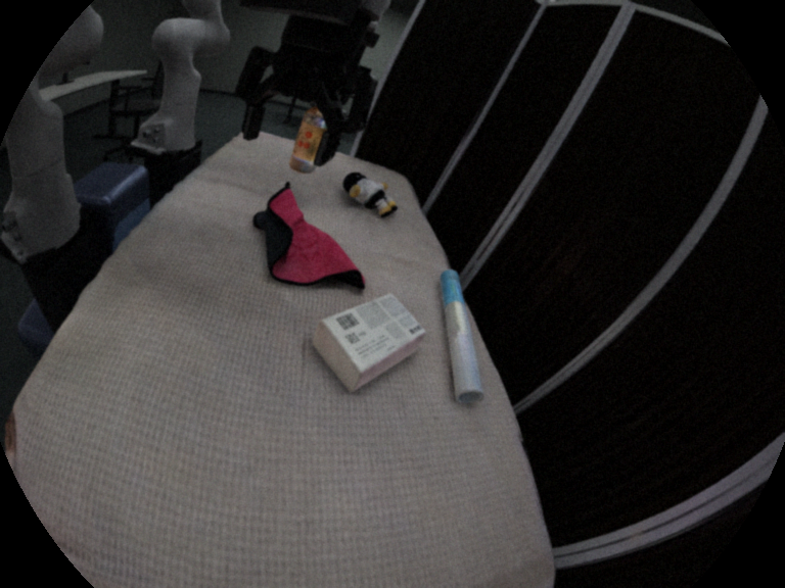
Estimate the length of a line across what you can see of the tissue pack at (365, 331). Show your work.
True size ≈ 10.1 cm
Edge pixels: (350, 309), (389, 368)
Apparent size = √((389 - 350)² + (368 - 309)²) = 71 px
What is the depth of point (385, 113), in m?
1.084
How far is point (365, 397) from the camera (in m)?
0.369
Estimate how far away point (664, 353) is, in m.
0.369
